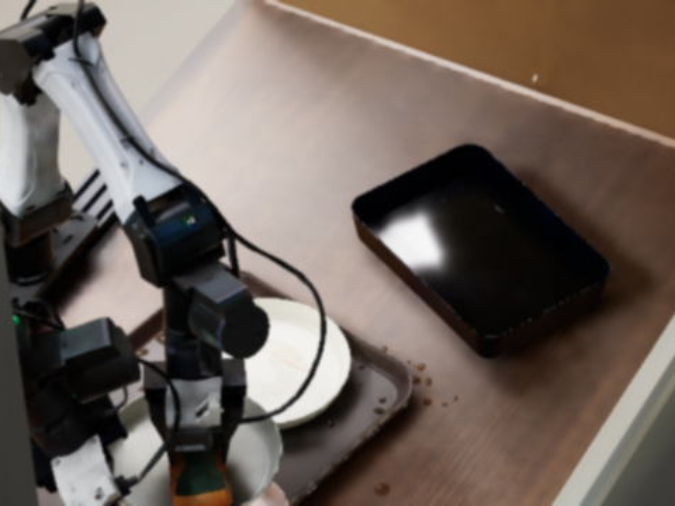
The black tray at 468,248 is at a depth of 3.26 metres.
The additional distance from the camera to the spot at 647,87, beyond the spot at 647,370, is 0.71 metres.
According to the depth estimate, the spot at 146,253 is 2.80 metres from the camera.
